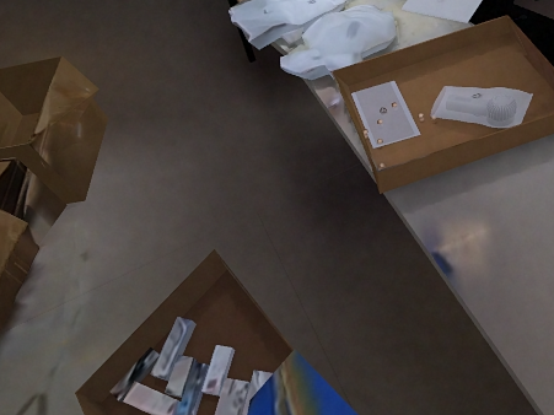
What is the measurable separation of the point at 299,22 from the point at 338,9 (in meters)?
0.13

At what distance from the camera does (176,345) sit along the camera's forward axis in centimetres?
130.5

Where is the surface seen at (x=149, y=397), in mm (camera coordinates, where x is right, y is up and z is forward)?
(-331, -493, 1234)

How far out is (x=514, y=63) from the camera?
108.9cm

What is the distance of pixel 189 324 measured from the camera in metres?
1.33

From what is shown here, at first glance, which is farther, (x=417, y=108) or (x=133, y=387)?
(x=133, y=387)

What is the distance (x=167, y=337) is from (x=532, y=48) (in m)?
1.18

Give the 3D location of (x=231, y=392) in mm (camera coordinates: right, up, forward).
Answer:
(-117, -474, 1203)

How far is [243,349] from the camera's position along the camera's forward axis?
4.201ft

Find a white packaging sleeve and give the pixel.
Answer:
[370,111]

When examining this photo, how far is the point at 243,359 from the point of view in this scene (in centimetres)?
126.4

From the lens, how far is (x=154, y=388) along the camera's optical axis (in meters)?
1.28

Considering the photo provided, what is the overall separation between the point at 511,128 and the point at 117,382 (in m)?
1.16

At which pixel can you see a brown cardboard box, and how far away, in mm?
[479, 46], 1146 mm

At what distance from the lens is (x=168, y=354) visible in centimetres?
129.5

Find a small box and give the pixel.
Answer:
(195, 398)

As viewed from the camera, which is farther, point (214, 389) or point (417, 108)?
point (214, 389)

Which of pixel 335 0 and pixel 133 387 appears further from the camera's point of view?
pixel 335 0

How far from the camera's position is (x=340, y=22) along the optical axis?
1245mm

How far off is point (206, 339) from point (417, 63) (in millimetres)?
912
